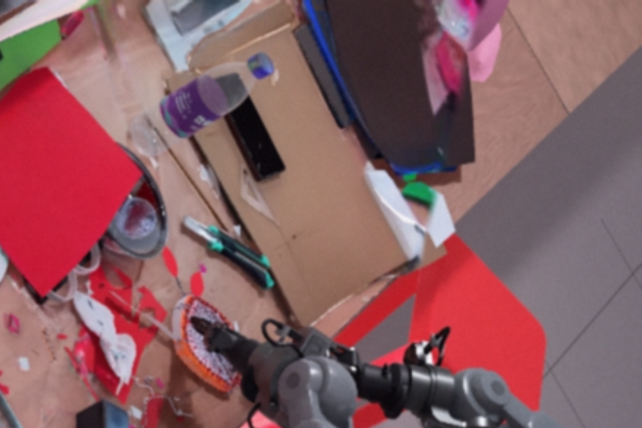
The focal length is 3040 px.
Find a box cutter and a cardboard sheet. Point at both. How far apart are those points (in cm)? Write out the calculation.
Box cutter: at (213, 238), depth ≈ 416.7 cm
Cardboard sheet: at (356, 244), depth ≈ 448.2 cm
Offset in the image plane ≈ 21.6 cm
Depth offset = 448.2 − 416.7 = 31.5 cm
Straight-line distance = √(offset in the image plane² + depth offset²) = √(21.6² + 31.5²) = 38.2 cm
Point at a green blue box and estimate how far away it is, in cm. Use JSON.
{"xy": [9, 40], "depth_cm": 398.9}
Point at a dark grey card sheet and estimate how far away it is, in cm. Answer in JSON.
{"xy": [427, 78], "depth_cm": 479.5}
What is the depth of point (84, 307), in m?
3.87
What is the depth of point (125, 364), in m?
3.85
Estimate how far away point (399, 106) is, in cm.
470.6
